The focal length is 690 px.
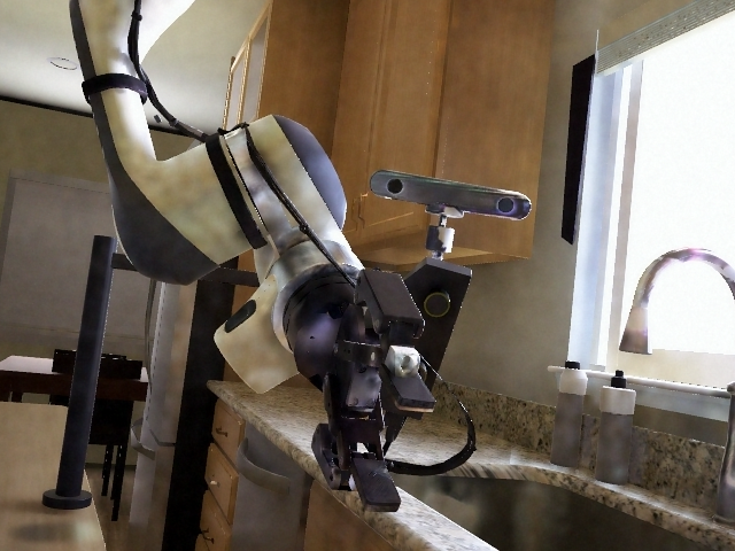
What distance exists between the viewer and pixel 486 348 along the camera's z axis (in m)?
1.943

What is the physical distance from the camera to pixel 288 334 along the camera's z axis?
502mm

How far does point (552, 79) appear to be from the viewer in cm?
181.9

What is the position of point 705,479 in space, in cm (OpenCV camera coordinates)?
(57.2, 34.5, 119.3)

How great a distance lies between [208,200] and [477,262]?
1587 millimetres

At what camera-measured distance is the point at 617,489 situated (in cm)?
127.1

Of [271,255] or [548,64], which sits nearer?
[271,255]

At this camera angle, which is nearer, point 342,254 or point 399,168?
point 342,254

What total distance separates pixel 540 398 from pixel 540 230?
425 mm

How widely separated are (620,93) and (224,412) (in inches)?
57.15

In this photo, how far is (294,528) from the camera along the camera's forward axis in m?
1.333

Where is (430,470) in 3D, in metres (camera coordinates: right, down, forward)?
(0.048, 0.151, 0.537)

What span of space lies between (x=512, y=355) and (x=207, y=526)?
3.689 ft

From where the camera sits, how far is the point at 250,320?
0.524 m

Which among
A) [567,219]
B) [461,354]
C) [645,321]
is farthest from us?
[461,354]

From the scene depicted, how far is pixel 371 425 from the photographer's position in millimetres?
448

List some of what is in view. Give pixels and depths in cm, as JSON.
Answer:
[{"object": "bottle", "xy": [611, 466], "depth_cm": 131.8}]

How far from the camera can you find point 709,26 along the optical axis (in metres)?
1.379
